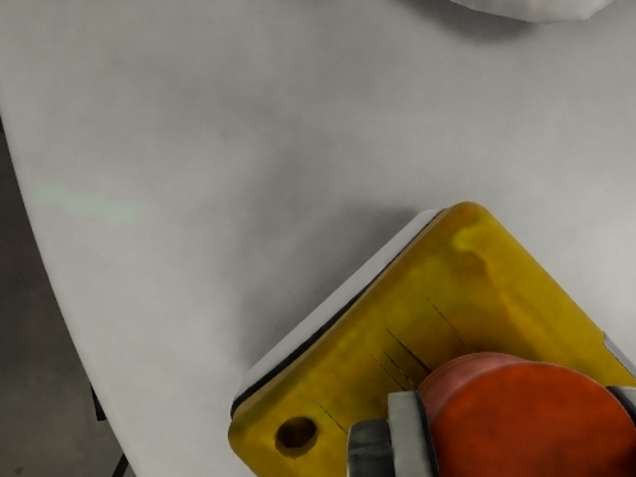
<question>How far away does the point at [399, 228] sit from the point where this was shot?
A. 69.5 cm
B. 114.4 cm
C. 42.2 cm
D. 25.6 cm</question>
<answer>D. 25.6 cm</answer>
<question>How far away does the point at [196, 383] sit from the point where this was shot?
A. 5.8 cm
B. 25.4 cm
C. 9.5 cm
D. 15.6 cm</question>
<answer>B. 25.4 cm</answer>
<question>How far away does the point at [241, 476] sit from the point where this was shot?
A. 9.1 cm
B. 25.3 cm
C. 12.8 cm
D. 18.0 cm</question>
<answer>B. 25.3 cm</answer>
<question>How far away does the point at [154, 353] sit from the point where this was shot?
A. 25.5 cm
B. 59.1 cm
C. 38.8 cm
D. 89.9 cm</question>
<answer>A. 25.5 cm</answer>
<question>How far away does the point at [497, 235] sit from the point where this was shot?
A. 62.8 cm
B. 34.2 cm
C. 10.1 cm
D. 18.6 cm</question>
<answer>D. 18.6 cm</answer>
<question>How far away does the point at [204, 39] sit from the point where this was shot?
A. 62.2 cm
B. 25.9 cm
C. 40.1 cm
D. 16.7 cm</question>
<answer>B. 25.9 cm</answer>
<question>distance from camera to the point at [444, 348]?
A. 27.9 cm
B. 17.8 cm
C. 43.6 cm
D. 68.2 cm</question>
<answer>B. 17.8 cm</answer>
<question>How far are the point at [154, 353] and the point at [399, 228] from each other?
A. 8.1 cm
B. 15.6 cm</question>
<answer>A. 8.1 cm</answer>
